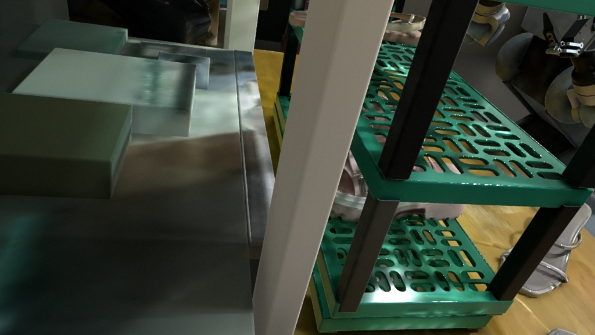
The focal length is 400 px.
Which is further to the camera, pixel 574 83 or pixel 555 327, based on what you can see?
pixel 574 83

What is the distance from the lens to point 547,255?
70.5cm

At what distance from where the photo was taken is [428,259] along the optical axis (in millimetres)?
556

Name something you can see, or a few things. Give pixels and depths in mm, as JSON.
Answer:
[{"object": "green shoe rack", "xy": [337, 312], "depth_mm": 471}, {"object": "dark rectangular box", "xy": [85, 135], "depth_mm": 309}]

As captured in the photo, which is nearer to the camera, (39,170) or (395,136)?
(39,170)

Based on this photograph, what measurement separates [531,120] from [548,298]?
0.72m

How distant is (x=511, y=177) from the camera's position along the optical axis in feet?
1.36

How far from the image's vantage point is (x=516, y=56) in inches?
41.74

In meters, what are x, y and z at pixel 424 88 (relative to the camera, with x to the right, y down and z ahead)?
(0.100, -0.062, 0.317)

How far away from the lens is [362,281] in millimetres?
444

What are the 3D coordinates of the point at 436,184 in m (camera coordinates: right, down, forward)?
(0.132, 0.016, 0.382)

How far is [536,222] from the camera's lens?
0.46m

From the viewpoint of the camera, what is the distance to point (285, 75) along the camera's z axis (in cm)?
90.9

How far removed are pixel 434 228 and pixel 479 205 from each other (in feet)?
0.90

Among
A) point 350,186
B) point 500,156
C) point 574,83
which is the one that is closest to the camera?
point 500,156

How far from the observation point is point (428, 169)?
398 millimetres

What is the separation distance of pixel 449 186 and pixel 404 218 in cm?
24.7

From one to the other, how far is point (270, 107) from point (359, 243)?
0.67 metres
